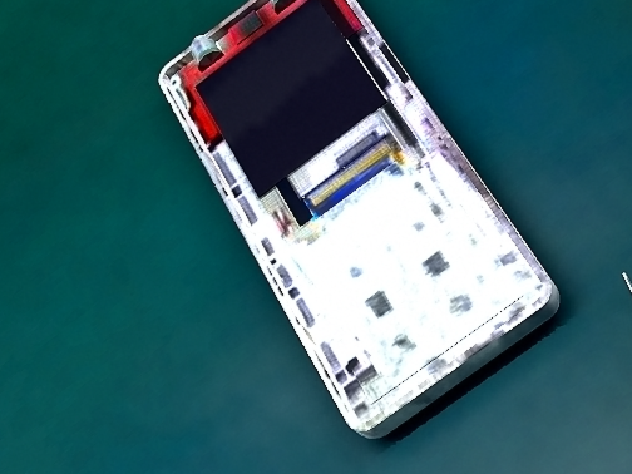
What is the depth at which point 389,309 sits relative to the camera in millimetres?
382

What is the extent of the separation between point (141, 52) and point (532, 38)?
122mm

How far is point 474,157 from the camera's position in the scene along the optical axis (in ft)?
1.308

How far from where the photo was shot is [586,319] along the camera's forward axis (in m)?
0.367

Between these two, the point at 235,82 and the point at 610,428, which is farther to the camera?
the point at 235,82

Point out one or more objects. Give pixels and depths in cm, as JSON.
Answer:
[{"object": "partly assembled phone", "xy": [350, 124], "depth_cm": 41.0}]

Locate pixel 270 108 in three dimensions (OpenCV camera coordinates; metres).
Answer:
(-0.012, -0.034, 0.424)

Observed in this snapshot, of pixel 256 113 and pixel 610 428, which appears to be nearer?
pixel 610 428

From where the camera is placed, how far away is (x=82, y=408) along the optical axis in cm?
42.1

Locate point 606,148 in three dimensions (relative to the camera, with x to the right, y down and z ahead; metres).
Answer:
(0.070, -0.021, 0.383)

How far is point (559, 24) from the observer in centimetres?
40.4

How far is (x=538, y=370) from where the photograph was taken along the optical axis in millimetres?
367

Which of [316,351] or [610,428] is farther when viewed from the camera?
[316,351]

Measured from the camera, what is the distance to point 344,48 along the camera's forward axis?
421mm

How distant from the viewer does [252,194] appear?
1.365ft

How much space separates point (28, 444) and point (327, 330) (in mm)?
93

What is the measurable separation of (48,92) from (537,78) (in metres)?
0.155

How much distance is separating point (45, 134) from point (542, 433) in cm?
18.5
